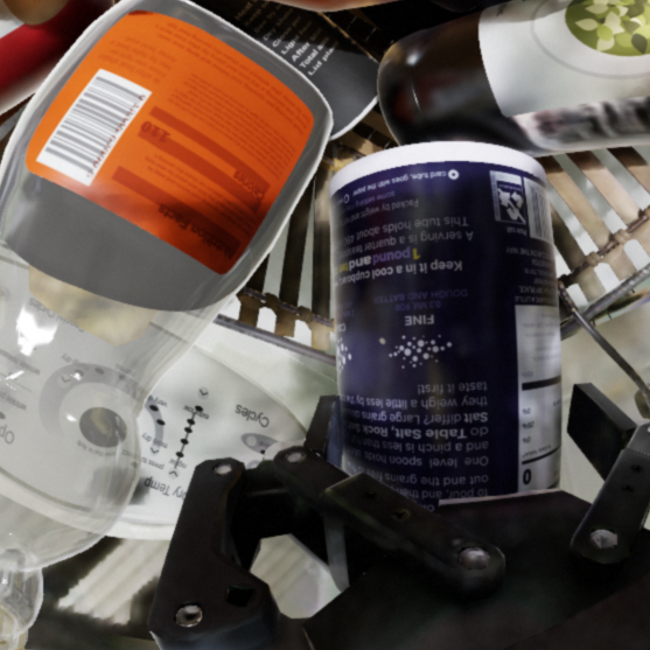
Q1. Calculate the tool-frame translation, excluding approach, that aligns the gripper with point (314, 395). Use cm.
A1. left by 8.1, down by 8.9

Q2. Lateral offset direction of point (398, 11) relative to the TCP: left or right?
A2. left

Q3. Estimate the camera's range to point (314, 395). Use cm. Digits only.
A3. 37.7

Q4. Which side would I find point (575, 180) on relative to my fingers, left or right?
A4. right

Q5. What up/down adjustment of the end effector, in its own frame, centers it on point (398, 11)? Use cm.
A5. up by 15.5

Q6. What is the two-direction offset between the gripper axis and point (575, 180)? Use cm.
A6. right by 8.5, up by 9.0

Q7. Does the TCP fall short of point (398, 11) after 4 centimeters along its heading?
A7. No

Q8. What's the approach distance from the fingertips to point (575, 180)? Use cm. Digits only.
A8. 9.3

